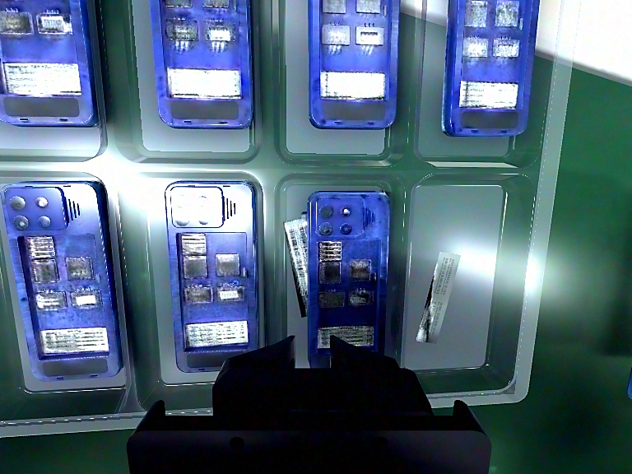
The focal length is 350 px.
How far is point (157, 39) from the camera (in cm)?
19.7
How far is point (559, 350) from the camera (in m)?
0.284
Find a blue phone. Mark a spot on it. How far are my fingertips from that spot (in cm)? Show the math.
Where the fingertips would meet: at (312, 345), depth ≈ 20.2 cm
Blue phone: at (360, 61), depth ≈ 21.6 cm
Ahead = object depth − fingertip depth = 21.6 − 20.2 = 1.4 cm
Right of the fingertips ≈ 3.0 cm
Down from the fingertips ≈ -17.2 cm
Total distance = √(ahead² + right² + down²) = √(1.4² + 3.0² + (-17.2)²) = 17.5 cm
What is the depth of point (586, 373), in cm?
29.1
